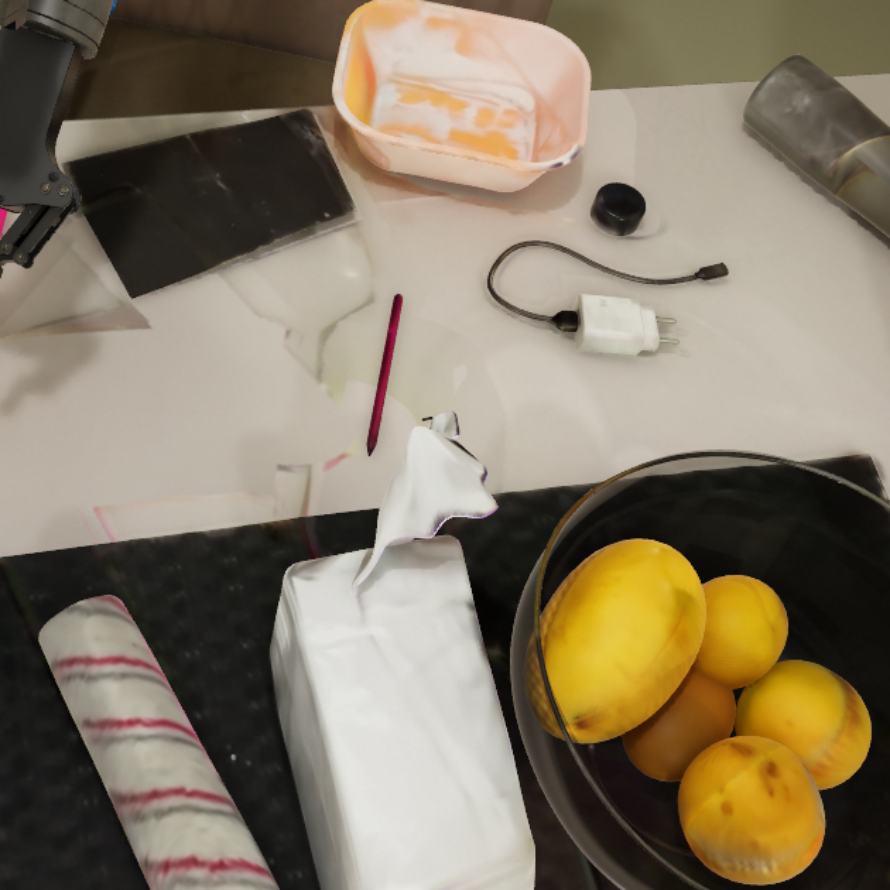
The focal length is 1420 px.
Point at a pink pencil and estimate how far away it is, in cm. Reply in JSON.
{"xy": [372, 442], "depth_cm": 94.4}
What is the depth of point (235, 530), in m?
0.895
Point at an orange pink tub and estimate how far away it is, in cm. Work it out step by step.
Pixel: (471, 110)
Edges: (334, 71), (588, 120)
Span in the image = sqrt((588 - 334)^2 + (120 - 71)^2) = 259 px
True span ≈ 19.2 cm
Depth = focal length * true span / span in the image = 1420 * 19.2 / 259 = 105.3 cm
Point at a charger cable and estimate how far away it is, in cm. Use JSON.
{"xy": [565, 317], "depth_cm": 101.5}
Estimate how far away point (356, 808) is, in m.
0.712
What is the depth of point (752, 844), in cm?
76.5
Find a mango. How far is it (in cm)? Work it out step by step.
Pixel: (756, 804)
Edges: (751, 736), (751, 883)
Span in the image = 883 - 736 = 147 px
True span ≈ 8.0 cm
Depth = focal length * true span / span in the image = 1420 * 8.0 / 147 = 77.3 cm
